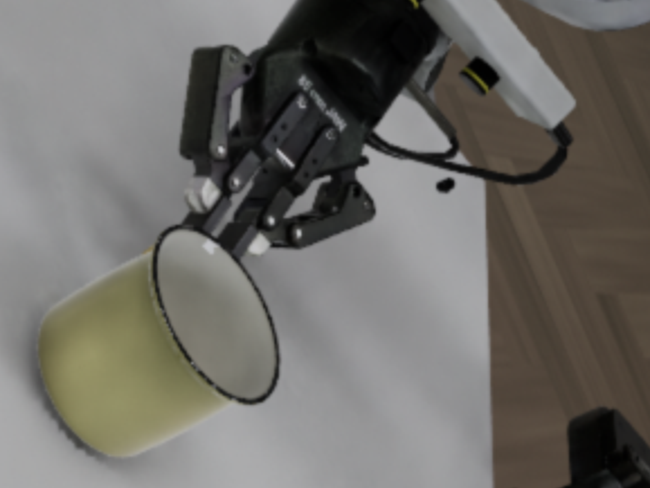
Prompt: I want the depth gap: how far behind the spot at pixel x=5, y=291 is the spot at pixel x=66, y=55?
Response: Approximately 6.5 in.

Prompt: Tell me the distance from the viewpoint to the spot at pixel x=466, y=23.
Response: Approximately 42.7 in.

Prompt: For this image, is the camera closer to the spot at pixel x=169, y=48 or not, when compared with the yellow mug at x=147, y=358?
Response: No.

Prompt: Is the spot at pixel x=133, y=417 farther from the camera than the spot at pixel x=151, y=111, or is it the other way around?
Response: The spot at pixel x=151, y=111.

